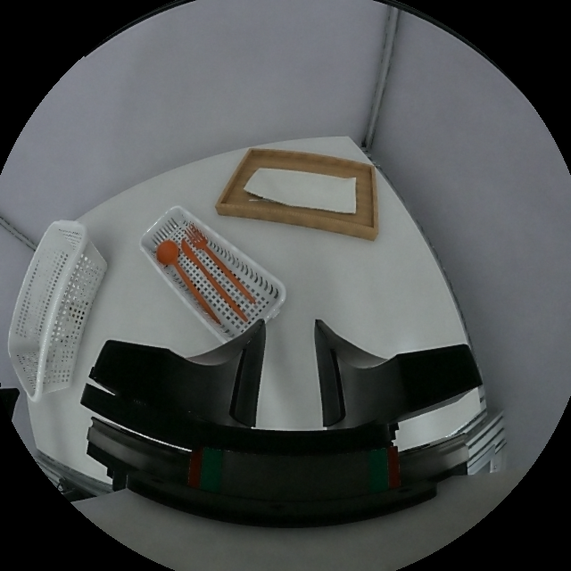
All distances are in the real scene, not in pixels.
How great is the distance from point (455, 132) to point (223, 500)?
48.1cm

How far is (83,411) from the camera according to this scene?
0.221 metres

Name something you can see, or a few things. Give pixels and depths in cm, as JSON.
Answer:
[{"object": "orange knife", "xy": [189, 252], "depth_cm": 32.3}, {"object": "orange spoon", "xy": [168, 255], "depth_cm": 32.3}, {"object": "white napkin", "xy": [340, 196], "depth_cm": 35.2}, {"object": "wooden tray", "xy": [246, 214], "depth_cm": 34.4}, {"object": "large white basket", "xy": [63, 235], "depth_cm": 29.6}, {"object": "small white tray", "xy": [181, 212], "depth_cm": 33.0}]

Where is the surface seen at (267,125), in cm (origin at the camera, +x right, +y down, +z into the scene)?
(-4.3, -37.9, 39.8)

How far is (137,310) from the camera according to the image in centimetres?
29.7

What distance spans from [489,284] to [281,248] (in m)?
0.385

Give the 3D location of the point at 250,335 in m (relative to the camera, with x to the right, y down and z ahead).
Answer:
(-0.018, 0.026, 0.107)

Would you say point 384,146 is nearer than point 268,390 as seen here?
No

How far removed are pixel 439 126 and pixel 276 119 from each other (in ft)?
1.174

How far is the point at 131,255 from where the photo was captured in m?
0.339

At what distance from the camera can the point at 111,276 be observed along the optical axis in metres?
0.324

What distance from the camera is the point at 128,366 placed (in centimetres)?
3.1

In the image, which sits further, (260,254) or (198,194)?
(198,194)

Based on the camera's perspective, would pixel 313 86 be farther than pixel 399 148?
No

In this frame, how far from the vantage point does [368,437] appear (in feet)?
0.076

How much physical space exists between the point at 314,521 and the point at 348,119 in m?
0.626

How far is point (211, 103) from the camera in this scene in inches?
12.18

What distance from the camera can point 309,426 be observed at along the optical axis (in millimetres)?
232
